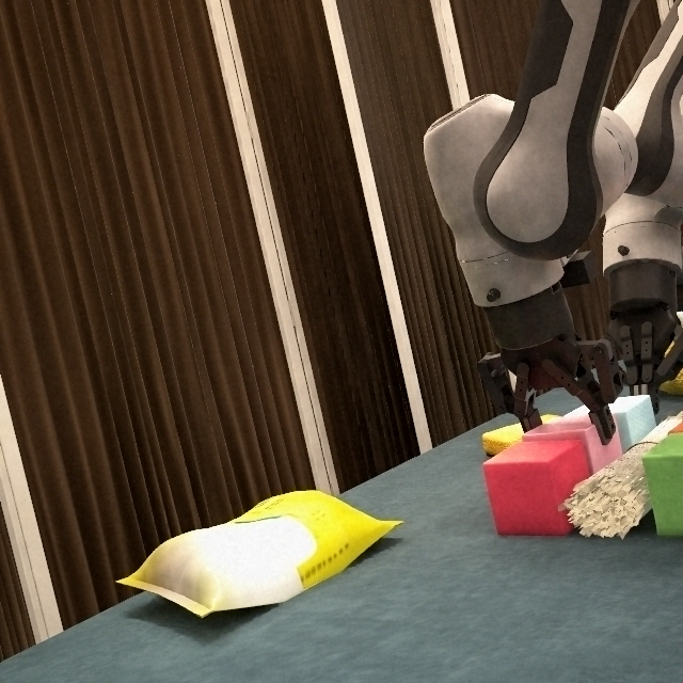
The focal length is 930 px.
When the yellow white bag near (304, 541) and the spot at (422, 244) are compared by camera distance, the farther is the spot at (422, 244).
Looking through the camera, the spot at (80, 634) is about 0.9 metres away.
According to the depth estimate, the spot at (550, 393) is 1.5 metres from the camera.
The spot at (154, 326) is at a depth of 1.4 metres.
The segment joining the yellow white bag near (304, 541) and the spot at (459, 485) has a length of 0.3 metres.
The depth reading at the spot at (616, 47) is 0.7 metres.
